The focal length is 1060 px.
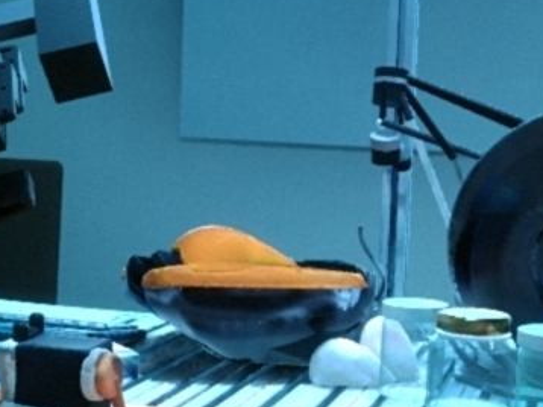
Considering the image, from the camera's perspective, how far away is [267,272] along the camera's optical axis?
986mm

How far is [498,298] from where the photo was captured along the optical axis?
39.36 inches

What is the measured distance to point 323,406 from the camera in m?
0.958

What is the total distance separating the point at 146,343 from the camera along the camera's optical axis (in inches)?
45.89

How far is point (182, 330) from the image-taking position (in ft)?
3.423

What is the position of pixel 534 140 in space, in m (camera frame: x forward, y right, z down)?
(0.980, 0.246, -0.060)

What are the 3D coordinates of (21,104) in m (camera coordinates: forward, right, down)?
(0.537, -0.120, -0.048)

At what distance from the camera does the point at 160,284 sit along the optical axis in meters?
0.986

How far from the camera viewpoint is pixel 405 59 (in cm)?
121.8

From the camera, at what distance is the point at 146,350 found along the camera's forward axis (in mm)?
1135

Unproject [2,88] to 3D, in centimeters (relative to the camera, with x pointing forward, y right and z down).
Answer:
(52.5, -12.6, -5.4)

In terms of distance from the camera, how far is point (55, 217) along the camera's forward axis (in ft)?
7.762
